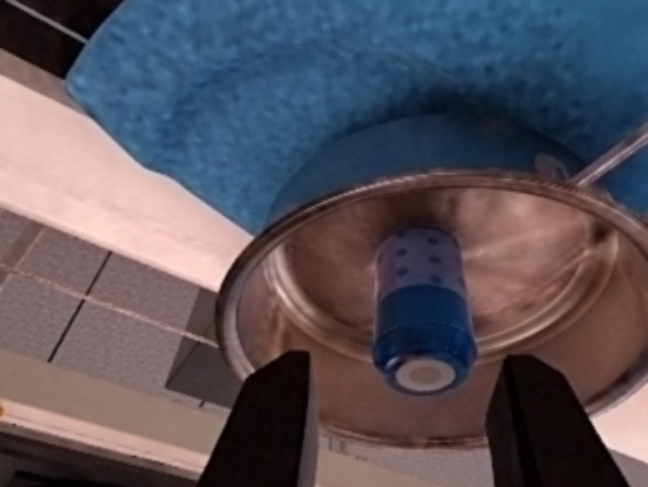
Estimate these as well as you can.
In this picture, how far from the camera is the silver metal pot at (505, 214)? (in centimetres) Approximately 11.8 cm.
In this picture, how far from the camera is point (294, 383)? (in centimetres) Approximately 9.7 cm.
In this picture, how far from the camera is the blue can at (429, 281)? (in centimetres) Approximately 10.8 cm.
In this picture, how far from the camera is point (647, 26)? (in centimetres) Approximately 8.6 cm.
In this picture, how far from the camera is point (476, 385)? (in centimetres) Approximately 14.9 cm.
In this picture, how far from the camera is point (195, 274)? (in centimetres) Approximately 16.1 cm.
